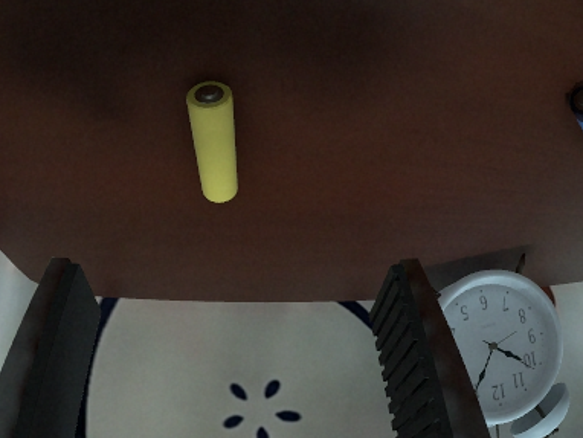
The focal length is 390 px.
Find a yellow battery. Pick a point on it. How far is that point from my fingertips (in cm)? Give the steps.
Where the fingertips would meet: pixel (234, 260), depth ≈ 9.6 cm
Yellow battery: pixel (205, 106), depth ≈ 11.0 cm
Ahead = object depth - fingertip depth = 11.0 - 9.6 = 1.4 cm
Right of the fingertips ≈ -0.9 cm
Down from the fingertips ≈ -4.3 cm
Total distance = √(ahead² + right² + down²) = √(1.4² + (-0.9)² + (-4.3)²) = 4.6 cm
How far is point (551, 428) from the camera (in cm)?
15.8
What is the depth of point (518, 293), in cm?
21.5
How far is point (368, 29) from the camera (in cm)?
10.0
